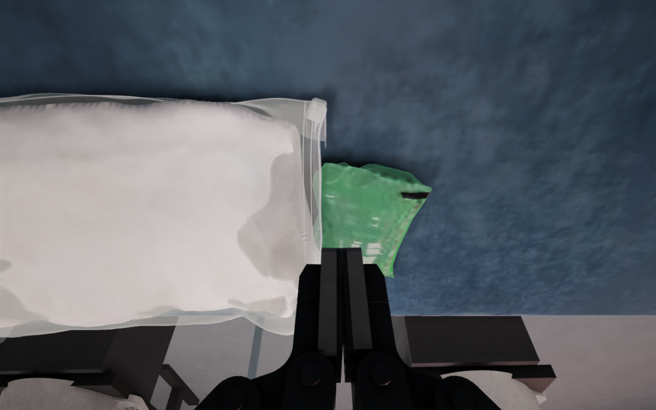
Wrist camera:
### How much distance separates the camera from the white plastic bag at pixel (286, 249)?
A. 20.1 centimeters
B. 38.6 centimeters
A

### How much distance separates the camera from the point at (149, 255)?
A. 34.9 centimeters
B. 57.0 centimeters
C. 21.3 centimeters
C

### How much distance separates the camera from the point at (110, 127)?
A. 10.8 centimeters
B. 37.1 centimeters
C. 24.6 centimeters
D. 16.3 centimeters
D

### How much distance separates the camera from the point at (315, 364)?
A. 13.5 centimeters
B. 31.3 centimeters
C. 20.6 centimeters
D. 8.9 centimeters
D

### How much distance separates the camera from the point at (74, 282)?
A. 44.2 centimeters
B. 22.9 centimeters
B

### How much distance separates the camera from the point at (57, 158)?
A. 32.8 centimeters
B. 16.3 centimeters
B

